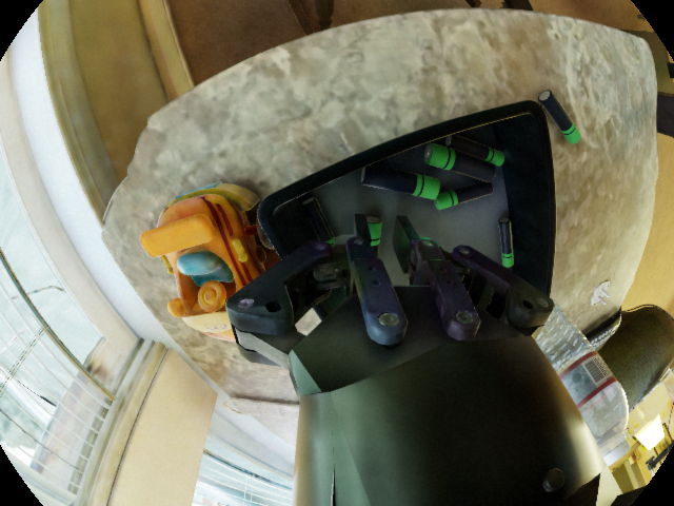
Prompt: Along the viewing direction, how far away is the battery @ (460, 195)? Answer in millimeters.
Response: 163 millimeters, roughly.

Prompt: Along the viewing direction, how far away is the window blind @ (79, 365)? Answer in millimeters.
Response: 177 millimeters, roughly.

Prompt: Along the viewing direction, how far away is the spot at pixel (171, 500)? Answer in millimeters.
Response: 187 millimeters, roughly.

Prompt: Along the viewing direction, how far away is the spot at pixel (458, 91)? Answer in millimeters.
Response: 143 millimeters, roughly.

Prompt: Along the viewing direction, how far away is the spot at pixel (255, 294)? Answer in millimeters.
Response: 90 millimeters, roughly.

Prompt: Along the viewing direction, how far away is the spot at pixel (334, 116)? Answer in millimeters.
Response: 154 millimeters, roughly.

